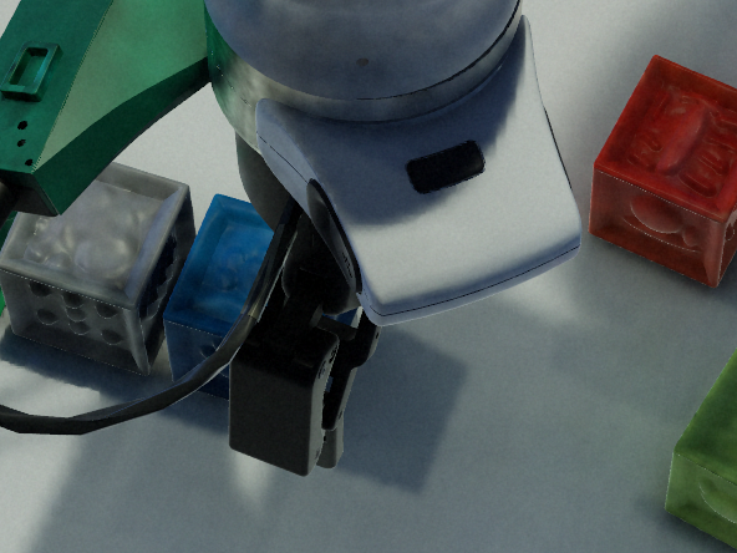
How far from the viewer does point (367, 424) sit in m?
1.192

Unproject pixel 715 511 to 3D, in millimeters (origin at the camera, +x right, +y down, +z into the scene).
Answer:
(122, 83, 1154)

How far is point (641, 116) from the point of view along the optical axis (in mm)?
1192

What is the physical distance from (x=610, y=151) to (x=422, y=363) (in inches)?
4.11

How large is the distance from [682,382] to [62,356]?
22.8cm

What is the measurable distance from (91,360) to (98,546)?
74 mm

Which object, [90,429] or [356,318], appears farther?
[356,318]

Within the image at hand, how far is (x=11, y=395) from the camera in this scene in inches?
47.25

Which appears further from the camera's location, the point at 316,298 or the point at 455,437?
the point at 455,437

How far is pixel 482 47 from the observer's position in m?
0.878

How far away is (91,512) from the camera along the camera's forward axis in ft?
3.863

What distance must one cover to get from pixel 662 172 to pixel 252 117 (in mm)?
309

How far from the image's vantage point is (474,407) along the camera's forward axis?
3.919 ft

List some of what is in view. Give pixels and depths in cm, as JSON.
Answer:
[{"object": "red-orange building block", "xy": [659, 167], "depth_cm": 118.2}]

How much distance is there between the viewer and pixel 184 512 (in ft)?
3.861

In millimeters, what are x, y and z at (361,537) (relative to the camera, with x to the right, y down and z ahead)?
(-2, 93, 1171)

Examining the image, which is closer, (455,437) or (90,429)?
(90,429)

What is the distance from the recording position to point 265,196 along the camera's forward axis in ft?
3.133
